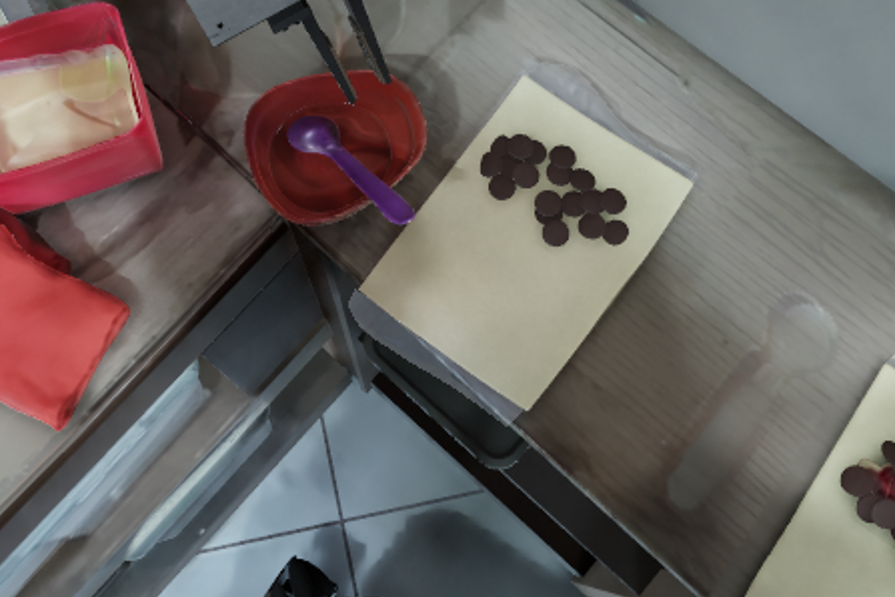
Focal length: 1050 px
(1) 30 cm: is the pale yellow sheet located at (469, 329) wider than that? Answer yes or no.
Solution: no
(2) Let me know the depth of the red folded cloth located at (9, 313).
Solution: 82 cm
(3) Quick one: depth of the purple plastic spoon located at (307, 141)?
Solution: 85 cm
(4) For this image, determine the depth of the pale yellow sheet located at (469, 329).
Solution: 82 cm
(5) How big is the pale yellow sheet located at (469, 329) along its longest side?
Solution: 26 cm
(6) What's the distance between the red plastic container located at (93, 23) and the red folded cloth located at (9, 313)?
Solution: 24 cm
